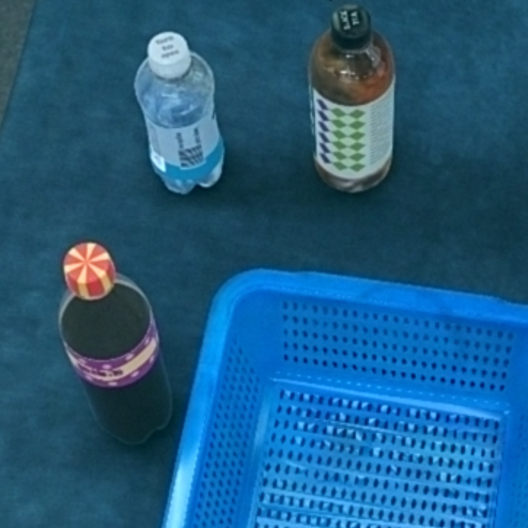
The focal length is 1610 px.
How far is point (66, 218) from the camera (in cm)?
131.5
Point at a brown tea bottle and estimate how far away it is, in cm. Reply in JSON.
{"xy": [366, 99], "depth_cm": 119.4}
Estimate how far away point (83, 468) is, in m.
1.219
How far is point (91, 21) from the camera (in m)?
1.401
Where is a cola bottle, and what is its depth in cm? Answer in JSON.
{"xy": [117, 344], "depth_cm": 106.8}
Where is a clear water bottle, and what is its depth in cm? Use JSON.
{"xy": [175, 127], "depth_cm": 122.9}
